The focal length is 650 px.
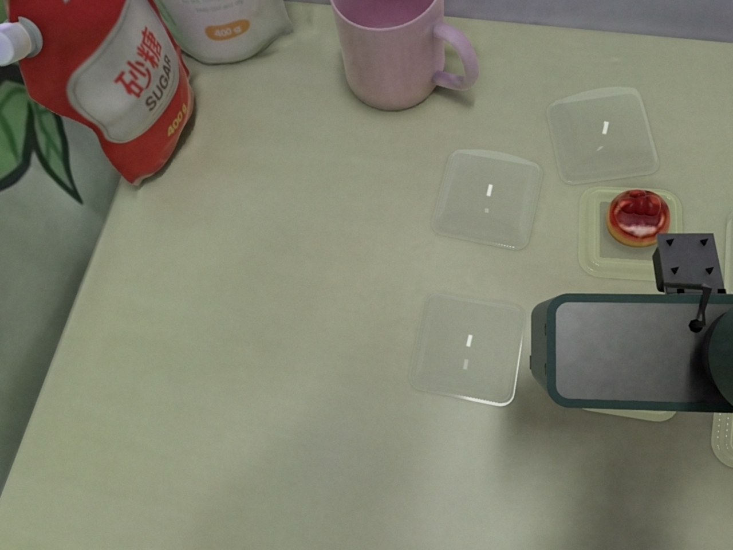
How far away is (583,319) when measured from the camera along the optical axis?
0.862 feet

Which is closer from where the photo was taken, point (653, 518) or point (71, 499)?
point (653, 518)

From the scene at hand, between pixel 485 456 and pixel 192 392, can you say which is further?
pixel 192 392

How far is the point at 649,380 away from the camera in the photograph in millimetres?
258

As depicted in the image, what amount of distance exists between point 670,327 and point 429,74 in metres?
0.31

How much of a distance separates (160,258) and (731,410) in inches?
15.83

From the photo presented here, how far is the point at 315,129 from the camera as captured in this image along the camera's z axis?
1.734 feet

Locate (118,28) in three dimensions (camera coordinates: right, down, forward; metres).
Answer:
(-0.161, -0.160, 0.425)

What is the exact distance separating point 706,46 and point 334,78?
293 mm

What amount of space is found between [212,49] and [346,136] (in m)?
0.14

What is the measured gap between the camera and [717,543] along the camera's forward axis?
0.40 meters

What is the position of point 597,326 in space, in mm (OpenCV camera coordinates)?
(93, 21, 262)

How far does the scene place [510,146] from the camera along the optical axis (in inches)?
19.73

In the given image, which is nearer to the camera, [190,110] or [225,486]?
[225,486]

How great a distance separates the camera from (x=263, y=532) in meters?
0.43

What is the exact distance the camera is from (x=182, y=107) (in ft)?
1.68

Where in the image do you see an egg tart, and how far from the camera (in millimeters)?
[645, 219], 449 millimeters

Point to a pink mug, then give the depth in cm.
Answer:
[410, 39], 45.2 cm

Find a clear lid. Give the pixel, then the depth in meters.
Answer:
(460, 362), 0.422 meters

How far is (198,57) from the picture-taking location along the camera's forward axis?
0.56m
